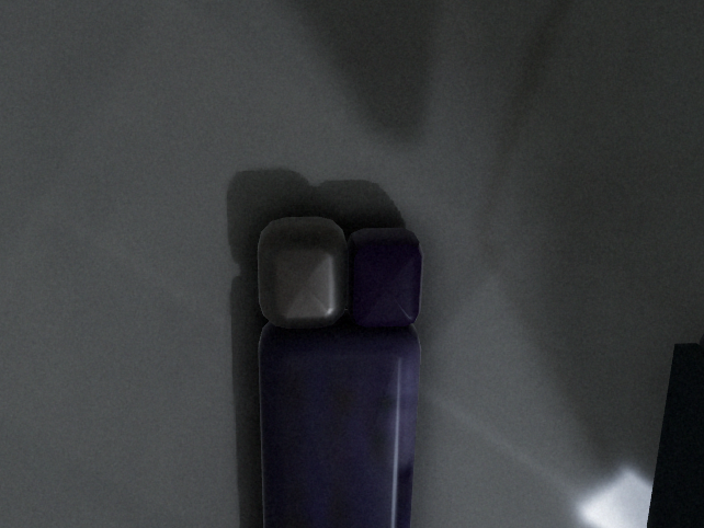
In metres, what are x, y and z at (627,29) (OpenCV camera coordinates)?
(0.035, -0.030, 0.112)

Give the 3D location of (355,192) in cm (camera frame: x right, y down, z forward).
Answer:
(0.0, -1.0, 11.5)

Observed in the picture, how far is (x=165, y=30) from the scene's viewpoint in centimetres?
10.6

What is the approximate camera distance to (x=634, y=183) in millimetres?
119

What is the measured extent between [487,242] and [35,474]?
8.1cm

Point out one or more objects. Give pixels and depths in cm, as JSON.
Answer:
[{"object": "purple lighter", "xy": [343, 398], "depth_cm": 11.3}]

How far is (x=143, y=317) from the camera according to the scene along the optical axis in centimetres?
11.8

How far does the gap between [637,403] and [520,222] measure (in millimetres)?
37

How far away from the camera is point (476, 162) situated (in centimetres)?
11.6

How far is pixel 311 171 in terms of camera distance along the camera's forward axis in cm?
11.4

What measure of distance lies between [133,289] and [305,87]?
0.127 feet

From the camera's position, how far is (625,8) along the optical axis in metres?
0.11

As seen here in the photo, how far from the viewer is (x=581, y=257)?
0.12 metres

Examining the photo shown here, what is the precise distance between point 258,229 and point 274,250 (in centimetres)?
1.0

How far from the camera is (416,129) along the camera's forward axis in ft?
0.37
